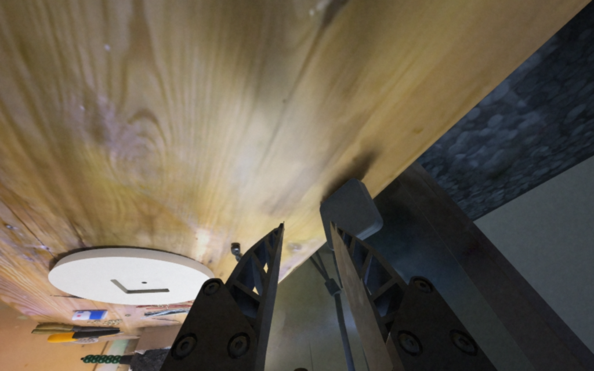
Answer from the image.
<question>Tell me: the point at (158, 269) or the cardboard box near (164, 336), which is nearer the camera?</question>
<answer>the point at (158, 269)</answer>
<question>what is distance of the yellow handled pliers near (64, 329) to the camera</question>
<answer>421mm</answer>
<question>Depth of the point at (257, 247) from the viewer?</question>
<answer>96mm</answer>
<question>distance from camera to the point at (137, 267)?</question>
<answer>253mm</answer>
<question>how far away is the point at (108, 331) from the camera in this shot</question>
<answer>489mm</answer>
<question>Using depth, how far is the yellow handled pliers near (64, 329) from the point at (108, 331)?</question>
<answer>94mm</answer>
